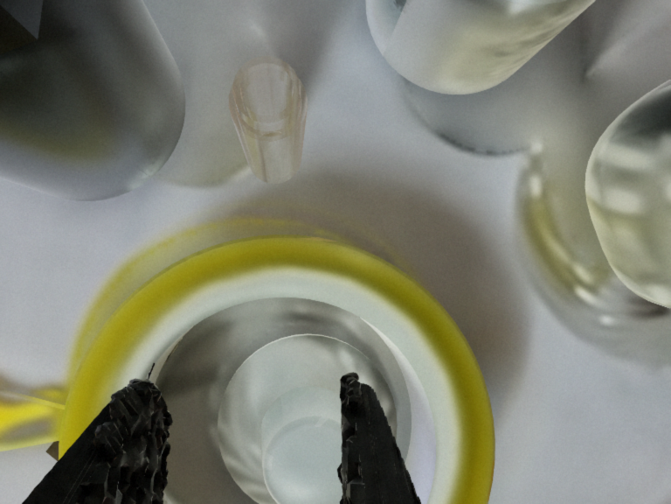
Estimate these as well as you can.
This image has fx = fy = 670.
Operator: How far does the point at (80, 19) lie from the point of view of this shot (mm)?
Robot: 109 mm
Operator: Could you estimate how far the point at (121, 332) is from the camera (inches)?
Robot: 6.8 in
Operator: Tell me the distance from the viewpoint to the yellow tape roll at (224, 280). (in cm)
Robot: 17.5 cm
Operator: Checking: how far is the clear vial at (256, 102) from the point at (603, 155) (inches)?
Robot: 3.7 in
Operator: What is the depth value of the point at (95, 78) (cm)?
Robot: 12.6 cm
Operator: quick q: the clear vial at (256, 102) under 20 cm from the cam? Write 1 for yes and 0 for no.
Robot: 1
